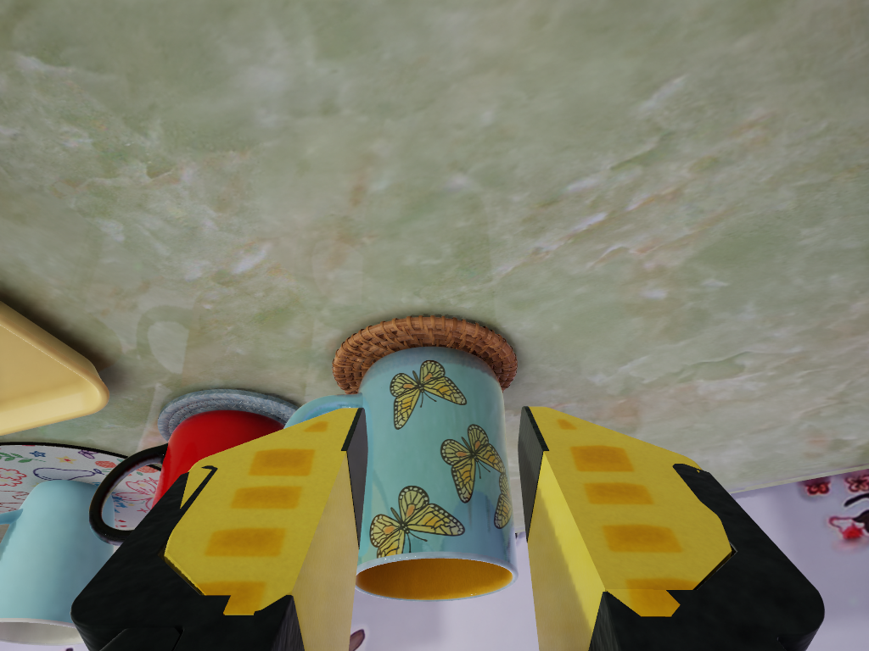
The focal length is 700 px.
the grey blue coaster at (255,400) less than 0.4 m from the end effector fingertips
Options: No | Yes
Yes
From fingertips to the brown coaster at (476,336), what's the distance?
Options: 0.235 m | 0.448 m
0.235 m
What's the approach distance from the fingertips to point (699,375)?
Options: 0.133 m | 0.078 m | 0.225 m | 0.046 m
0.225 m
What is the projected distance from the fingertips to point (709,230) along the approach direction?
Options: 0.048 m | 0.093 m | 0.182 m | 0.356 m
0.182 m
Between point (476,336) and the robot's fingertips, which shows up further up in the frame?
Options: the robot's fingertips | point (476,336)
point (476,336)
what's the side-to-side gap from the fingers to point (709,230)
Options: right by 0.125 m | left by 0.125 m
right by 0.125 m
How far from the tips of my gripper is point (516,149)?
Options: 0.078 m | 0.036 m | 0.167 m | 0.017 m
0.167 m
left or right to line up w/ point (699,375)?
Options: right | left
right
